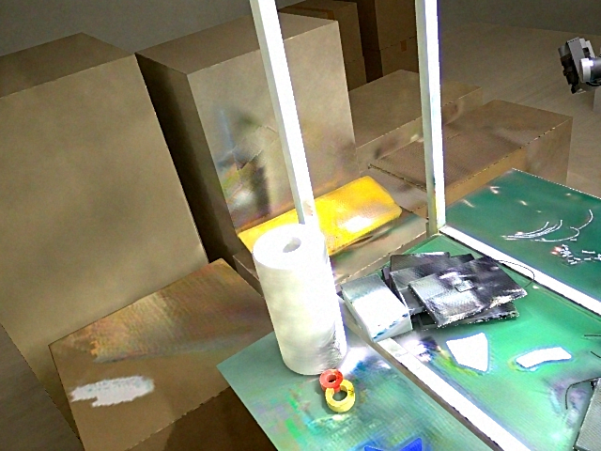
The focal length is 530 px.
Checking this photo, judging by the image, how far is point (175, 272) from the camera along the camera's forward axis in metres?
2.092

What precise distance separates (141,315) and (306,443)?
2.953ft

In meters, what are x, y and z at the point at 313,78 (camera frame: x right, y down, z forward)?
(0.047, -0.539, 1.942)

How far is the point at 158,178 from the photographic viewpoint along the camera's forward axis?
1904 millimetres

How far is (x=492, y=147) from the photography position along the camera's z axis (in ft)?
8.871

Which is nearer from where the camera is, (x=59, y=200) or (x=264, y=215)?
(x=59, y=200)

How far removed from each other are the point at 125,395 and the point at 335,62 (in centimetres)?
134.0

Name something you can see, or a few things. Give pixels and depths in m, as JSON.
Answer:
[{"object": "red tape roll", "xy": [334, 374], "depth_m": 1.209}, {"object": "white sheet", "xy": [476, 359], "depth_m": 1.190}, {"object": "grey box", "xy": [385, 311], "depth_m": 1.274}]

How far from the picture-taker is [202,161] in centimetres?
195.8

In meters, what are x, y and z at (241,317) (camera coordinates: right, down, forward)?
(-0.188, 0.293, 1.691)

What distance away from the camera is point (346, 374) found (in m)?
1.229

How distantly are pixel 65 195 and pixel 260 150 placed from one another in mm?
682

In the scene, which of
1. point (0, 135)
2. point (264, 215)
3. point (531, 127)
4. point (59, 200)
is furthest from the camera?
point (531, 127)

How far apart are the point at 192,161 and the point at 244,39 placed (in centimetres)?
50.2

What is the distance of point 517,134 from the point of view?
275.7cm

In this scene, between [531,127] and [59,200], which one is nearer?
[59,200]

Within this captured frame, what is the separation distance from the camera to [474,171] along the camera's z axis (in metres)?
2.545

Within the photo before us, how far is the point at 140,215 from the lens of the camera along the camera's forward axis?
1.920 meters
